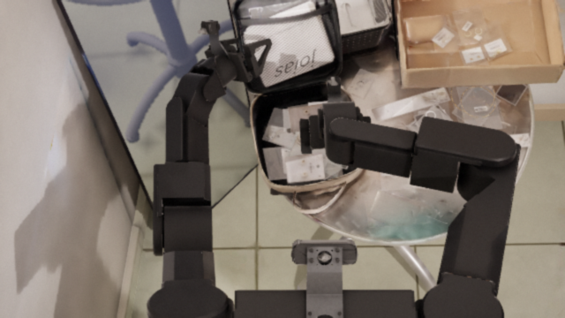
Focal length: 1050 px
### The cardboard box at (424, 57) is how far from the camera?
7.1 feet

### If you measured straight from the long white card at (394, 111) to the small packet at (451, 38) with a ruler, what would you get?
0.6 feet

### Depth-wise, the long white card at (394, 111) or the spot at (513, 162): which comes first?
the spot at (513, 162)

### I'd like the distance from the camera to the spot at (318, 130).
6.5 feet

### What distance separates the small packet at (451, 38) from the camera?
7.1 feet

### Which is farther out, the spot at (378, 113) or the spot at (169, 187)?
the spot at (378, 113)

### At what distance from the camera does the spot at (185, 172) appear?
6.3 feet

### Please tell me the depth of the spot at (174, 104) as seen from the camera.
6.6 feet

